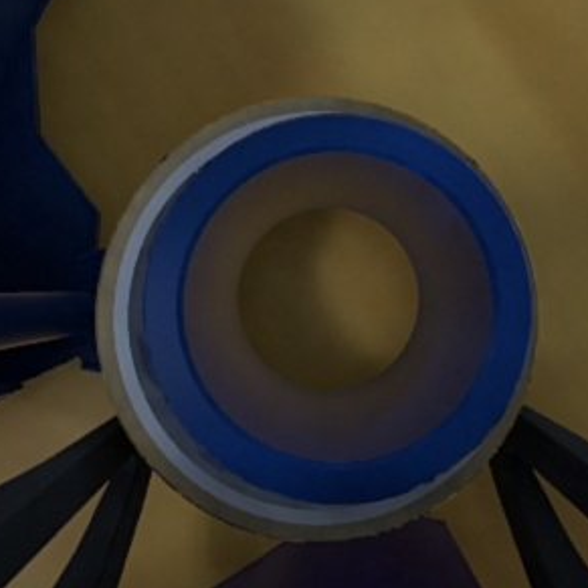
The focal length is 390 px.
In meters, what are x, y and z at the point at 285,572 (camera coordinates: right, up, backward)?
(-0.001, -0.073, -0.113)

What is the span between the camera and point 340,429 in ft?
0.30

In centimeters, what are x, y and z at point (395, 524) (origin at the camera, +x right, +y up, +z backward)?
(2.1, -4.3, -8.0)

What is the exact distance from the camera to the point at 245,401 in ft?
0.29

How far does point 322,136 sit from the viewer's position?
7.1 cm

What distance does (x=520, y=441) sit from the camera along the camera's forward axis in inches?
3.43

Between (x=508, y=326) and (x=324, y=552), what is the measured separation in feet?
0.28

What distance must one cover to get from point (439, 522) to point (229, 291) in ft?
0.31

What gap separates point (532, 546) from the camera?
0.282 feet

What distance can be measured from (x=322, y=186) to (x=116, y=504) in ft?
0.30

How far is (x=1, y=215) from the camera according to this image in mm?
128

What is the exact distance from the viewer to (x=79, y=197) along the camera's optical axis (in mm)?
126

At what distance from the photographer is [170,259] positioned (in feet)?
0.24

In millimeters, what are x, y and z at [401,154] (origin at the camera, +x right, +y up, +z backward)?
(21, 28, -70)

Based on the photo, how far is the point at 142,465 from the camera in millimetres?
105
